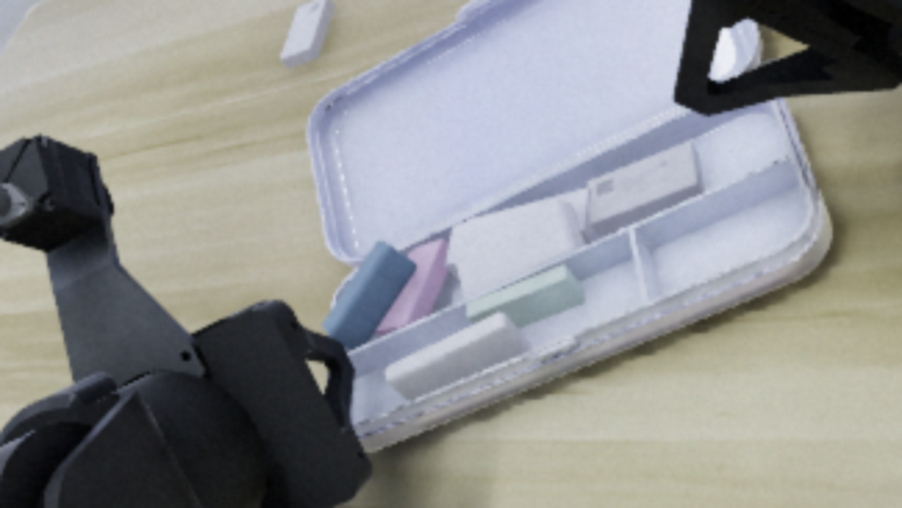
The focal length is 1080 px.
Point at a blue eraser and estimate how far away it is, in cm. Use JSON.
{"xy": [376, 281], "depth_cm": 43.3}
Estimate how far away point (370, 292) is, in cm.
43.4
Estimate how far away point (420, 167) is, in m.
0.483
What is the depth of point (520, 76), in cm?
46.7
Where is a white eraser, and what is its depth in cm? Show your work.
Pixel: (503, 251)
Edges: (461, 277), (576, 219)
Size in the image = sqrt((576 - 461)**2 + (277 - 219)**2) = 129 px
Real size ~ 5.1 cm
Distance = focal length * real size / size in the image = 1080 * 5.1 / 129 = 42.7 cm
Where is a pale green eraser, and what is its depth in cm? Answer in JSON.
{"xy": [534, 301], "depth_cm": 40.1}
